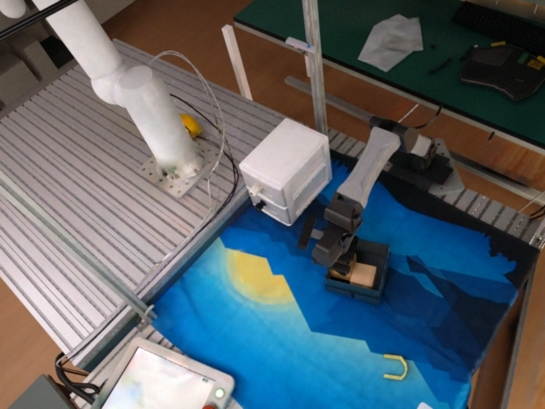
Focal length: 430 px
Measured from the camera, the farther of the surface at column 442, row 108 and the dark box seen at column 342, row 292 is the surface at column 442, row 108.
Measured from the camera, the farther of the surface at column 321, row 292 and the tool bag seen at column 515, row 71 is the tool bag seen at column 515, row 71.
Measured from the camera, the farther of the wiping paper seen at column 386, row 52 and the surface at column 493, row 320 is the wiping paper seen at column 386, row 52.
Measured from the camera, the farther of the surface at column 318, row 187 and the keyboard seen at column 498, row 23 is the keyboard seen at column 498, row 23.
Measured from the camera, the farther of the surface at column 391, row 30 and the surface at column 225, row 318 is the surface at column 391, row 30.
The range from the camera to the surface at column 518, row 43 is 5.5 ft.
